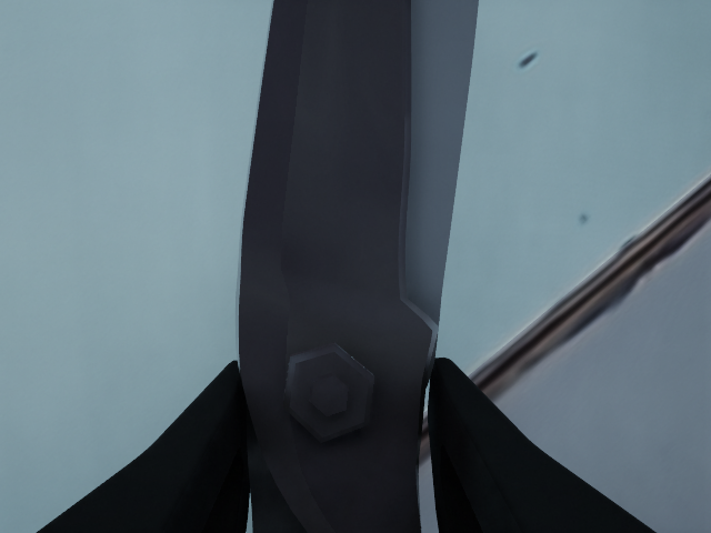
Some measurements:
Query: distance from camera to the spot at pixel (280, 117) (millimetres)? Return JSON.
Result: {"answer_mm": 97}
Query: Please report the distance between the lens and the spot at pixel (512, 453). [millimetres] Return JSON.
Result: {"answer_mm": 79}
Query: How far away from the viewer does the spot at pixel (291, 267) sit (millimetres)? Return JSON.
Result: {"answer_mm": 100}
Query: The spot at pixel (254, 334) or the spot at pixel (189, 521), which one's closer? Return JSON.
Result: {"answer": "spot at pixel (189, 521)"}
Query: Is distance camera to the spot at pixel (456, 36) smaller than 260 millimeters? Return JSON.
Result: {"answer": true}
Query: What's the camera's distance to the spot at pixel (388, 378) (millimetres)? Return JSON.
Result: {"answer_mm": 103}
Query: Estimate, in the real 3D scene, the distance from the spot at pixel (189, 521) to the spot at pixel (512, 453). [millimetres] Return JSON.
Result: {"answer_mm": 38}
